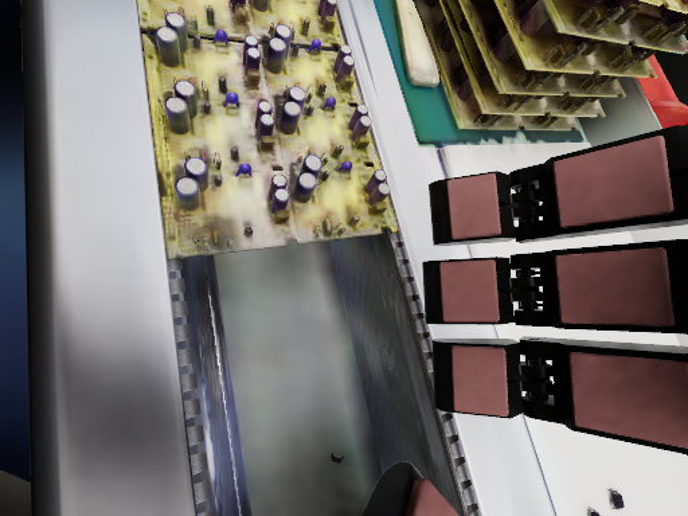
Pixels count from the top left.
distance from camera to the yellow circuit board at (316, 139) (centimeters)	24.2
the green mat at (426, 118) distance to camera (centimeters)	28.0
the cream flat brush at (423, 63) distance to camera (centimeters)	28.5
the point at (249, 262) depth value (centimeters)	33.3
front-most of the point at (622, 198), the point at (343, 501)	point at (622, 198)
